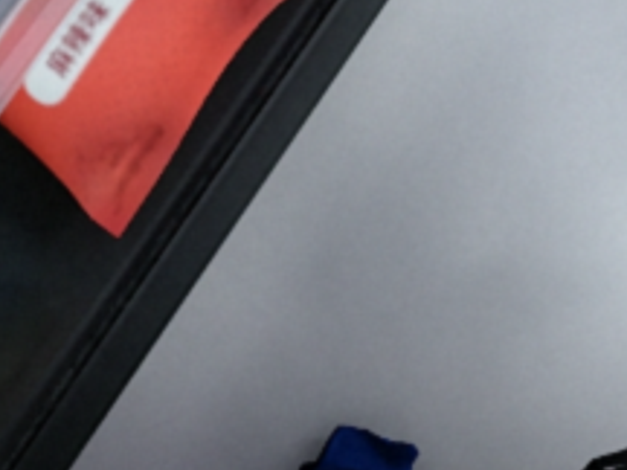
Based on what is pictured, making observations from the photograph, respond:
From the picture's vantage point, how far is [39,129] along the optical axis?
544 mm

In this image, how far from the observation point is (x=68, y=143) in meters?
0.546

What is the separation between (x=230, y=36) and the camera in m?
0.576

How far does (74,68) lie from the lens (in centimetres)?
54.0

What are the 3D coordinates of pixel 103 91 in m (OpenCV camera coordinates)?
(-0.079, -0.054, 0.546)

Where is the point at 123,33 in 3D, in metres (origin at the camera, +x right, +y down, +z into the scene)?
(-0.072, -0.076, 0.547)

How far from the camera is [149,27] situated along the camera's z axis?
1.813 ft

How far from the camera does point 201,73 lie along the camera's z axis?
570 mm

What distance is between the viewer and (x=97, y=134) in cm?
54.8

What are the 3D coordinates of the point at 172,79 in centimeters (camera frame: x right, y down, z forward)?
(-5.5, -6.0, 56.5)

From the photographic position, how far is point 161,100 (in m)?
0.563

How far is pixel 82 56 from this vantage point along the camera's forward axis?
54.1 cm
